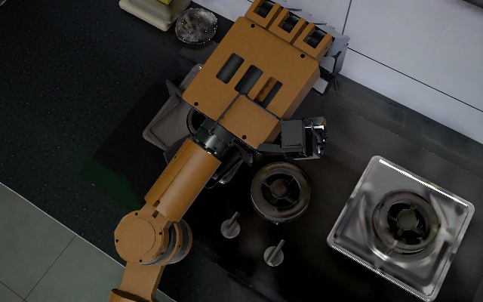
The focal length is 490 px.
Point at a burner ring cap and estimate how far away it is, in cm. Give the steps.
Pixel: (432, 217)
Endpoints: (384, 197), (430, 243)
Size in pixels = sqrt((430 - 384)^2 + (243 - 197)^2) = 65 px
True size ≈ 10.7 cm
Distance = focal length * true size / size in pixels = 490 * 10.7 / 65 = 80.7 cm
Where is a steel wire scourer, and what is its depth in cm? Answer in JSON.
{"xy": [203, 26], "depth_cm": 104.4}
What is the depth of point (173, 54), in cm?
106.4
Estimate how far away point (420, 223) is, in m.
0.875
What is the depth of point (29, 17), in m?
1.117
